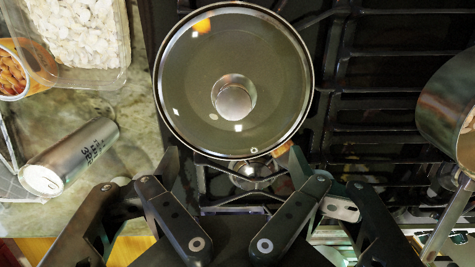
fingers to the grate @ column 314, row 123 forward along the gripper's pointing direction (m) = 0.184
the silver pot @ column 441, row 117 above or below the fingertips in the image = above
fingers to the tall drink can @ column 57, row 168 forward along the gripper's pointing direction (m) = 0.068
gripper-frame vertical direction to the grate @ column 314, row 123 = down
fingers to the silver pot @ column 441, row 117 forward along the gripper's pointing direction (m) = 0.102
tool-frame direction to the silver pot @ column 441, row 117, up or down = down
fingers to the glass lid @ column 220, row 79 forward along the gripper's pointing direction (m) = 0.101
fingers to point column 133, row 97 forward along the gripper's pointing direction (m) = 0.214
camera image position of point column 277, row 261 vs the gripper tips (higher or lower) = lower
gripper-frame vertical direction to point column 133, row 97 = down
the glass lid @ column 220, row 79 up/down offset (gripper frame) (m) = up 0.033
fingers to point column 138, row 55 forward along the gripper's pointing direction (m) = 0.214
